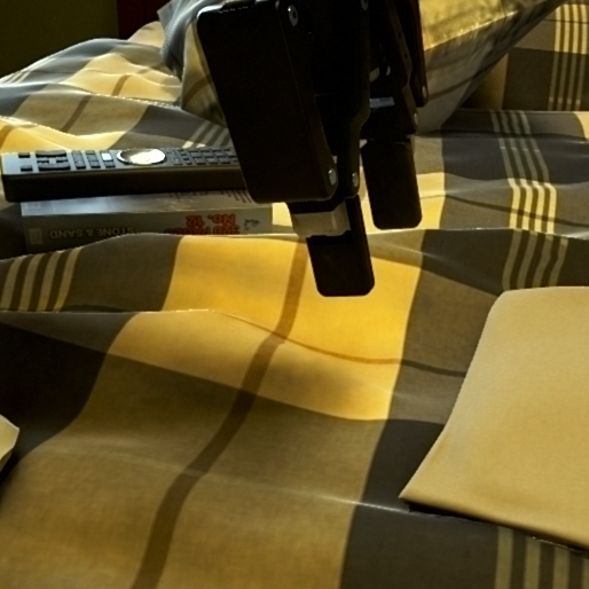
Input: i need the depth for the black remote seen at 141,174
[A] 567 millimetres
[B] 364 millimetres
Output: [A]
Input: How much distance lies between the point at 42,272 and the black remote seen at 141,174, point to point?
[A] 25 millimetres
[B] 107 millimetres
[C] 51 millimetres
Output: [B]
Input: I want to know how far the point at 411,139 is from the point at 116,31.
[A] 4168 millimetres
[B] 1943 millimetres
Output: [B]
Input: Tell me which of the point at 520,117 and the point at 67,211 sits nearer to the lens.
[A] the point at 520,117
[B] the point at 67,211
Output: [B]
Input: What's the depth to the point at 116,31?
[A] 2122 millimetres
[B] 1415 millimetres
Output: [A]
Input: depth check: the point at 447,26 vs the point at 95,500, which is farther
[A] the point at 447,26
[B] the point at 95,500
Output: [A]
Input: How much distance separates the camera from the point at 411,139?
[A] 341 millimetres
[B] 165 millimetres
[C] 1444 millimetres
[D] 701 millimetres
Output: [A]
